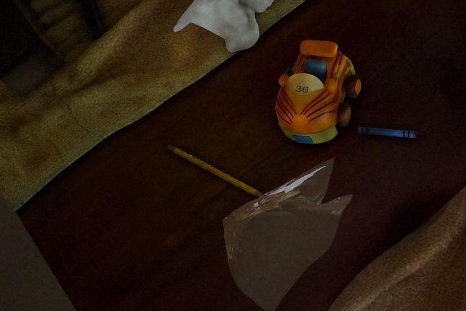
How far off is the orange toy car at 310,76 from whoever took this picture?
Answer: 108.9 centimeters
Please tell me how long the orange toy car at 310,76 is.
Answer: 13.0 centimeters
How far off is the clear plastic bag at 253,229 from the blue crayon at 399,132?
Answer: 21.2 centimeters
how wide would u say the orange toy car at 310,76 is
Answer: 9.0 centimeters
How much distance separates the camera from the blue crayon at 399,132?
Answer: 108.3 centimeters
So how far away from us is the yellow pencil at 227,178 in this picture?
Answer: 113.1 centimeters
